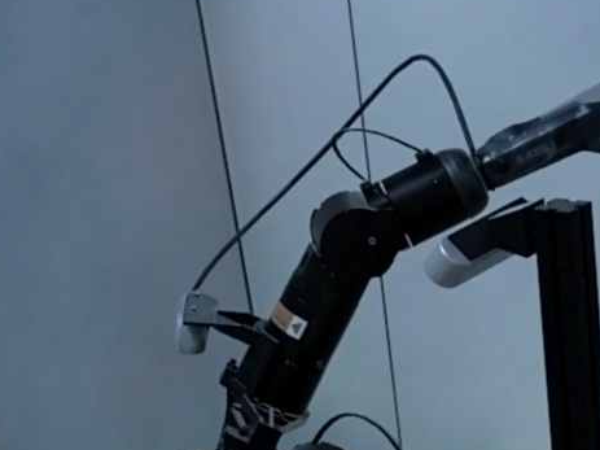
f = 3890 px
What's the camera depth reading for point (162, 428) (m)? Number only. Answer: 3.53
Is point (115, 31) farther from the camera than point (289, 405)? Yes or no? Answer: Yes
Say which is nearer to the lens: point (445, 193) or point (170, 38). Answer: point (445, 193)
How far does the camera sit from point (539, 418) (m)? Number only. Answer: 3.51
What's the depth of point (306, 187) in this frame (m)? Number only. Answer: 3.58
